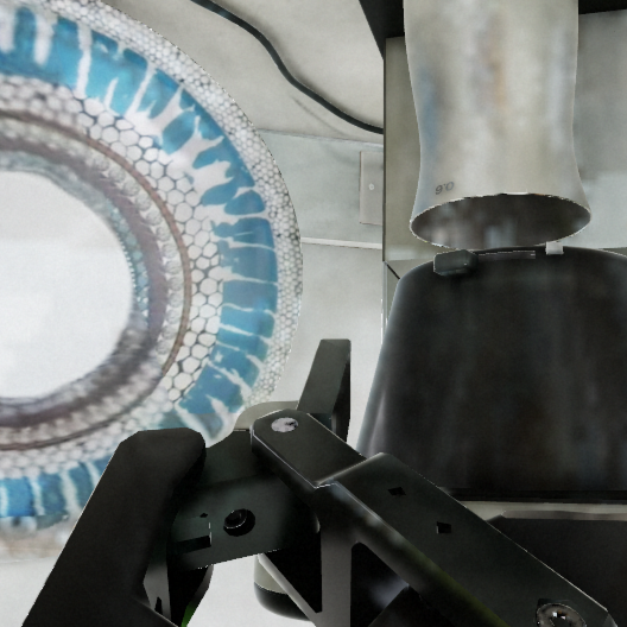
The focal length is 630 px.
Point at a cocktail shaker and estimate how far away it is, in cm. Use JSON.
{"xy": [511, 37], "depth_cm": 26.7}
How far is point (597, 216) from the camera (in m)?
0.357
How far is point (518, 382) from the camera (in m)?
0.201
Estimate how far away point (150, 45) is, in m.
0.435
